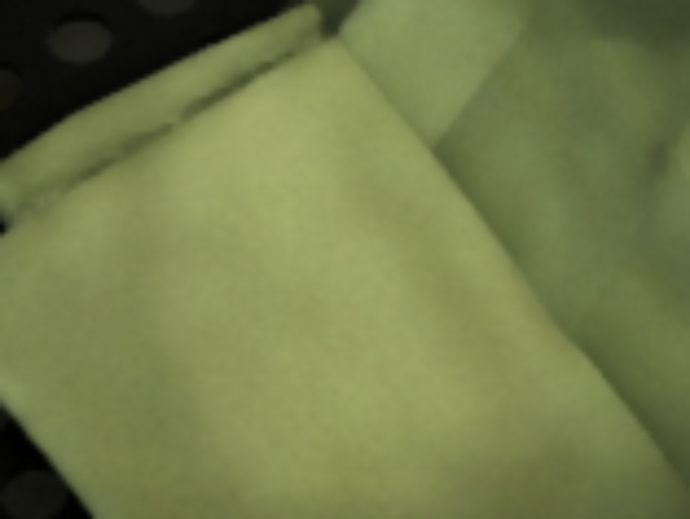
Depth to the spot at pixel (x=384, y=54), please. Report lengths in meters.
=> It's roughly 0.840 meters from the lens.
Depth of the spot at pixel (x=468, y=32) from the viewer? Report lengths in meters.
=> Roughly 0.828 meters.
Give the depth of the spot at pixel (x=63, y=204) relative to the camera. Report lengths in meters.
=> About 0.827 meters from the camera.
